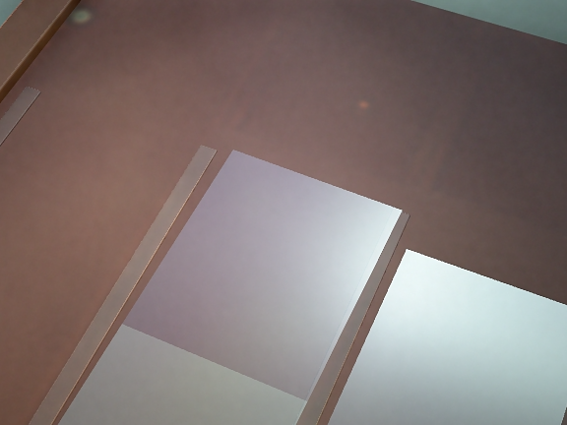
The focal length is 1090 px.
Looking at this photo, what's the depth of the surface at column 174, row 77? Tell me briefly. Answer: About 258 mm.
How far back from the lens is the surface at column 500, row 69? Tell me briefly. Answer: It's 261 mm away.
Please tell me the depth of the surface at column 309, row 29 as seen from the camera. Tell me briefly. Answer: Somewhere near 269 mm.
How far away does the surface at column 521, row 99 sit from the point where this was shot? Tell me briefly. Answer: I'd estimate 255 mm.
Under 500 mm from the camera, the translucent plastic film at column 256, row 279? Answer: yes
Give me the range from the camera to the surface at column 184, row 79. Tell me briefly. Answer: It's 258 mm away.
